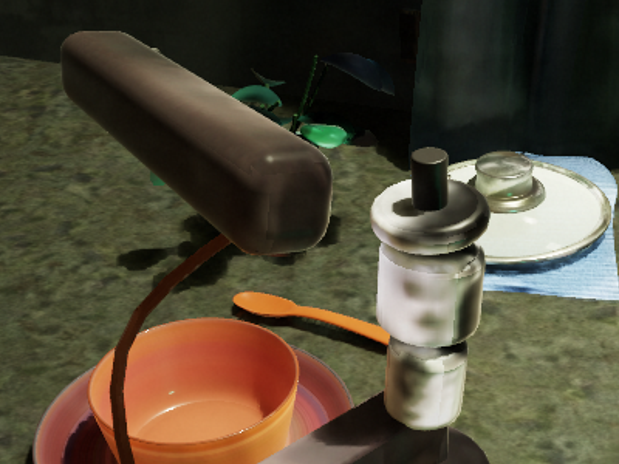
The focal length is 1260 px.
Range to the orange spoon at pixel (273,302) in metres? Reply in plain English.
The orange spoon at pixel (273,302) appears at a camera distance of 0.880 m.
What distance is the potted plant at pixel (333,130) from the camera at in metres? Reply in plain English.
The camera is separated from the potted plant at pixel (333,130) by 0.886 m.
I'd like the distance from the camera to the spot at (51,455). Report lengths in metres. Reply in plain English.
The camera is separated from the spot at (51,455) by 0.738 m.
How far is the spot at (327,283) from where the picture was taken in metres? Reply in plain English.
The depth of the spot at (327,283) is 0.906 m.
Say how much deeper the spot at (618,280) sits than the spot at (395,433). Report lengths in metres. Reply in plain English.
With the spot at (395,433) set to zero depth, the spot at (618,280) sits at 0.445 m.
